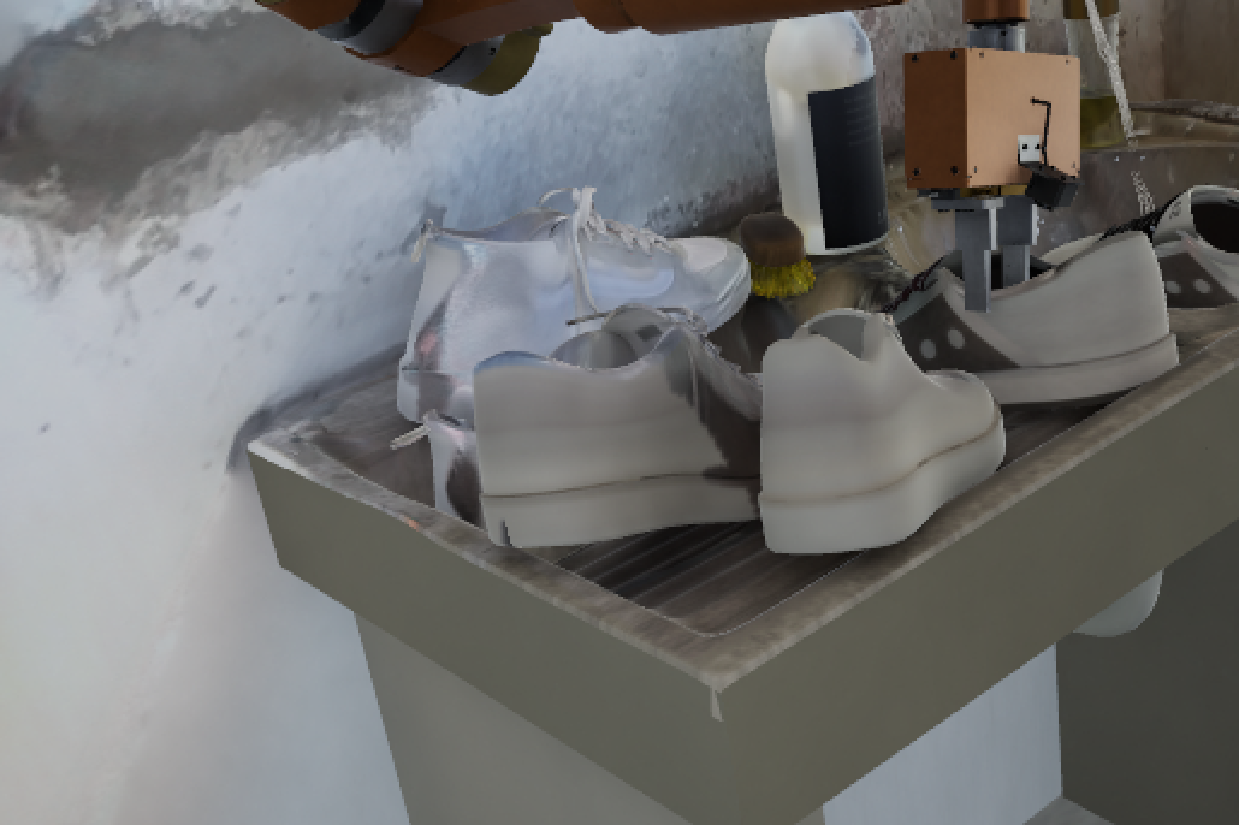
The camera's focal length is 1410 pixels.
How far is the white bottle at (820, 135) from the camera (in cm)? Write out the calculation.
Physical size ≈ 9.1 cm
Edges: (775, 141), (880, 128)
Size in pixels = √((880 − 775)² + (141 − 128)²) = 106 px
Distance = focal length × physical size ÷ size in pixels = 1410 × 9.1 ÷ 106 = 121.0 cm
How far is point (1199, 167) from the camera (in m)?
1.387
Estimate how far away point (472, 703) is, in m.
0.979
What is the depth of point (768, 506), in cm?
74.6
